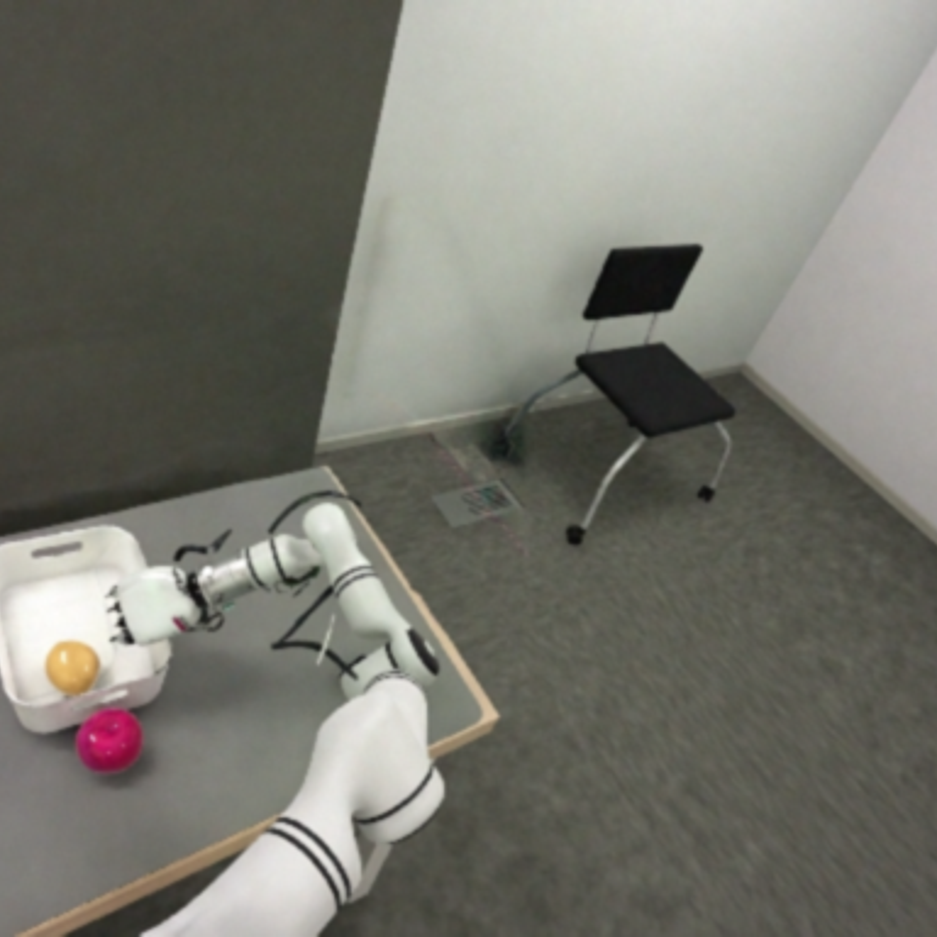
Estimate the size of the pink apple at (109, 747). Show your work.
Physical size ~ 8.1 cm
Edge pixels: (109, 707), (109, 773)
Apparent size = 773 - 707 = 66 px
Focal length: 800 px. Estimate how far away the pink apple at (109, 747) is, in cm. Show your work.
Depth = focal length * physical size / apparent size = 800 * 8.1 / 66 = 98.2 cm
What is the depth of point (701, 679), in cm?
248.9
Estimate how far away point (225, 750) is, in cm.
111.8
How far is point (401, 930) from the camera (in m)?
1.737
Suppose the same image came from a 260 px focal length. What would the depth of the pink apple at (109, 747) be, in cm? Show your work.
Depth = focal length * physical size / apparent size = 260 * 8.1 / 66 = 31.9 cm
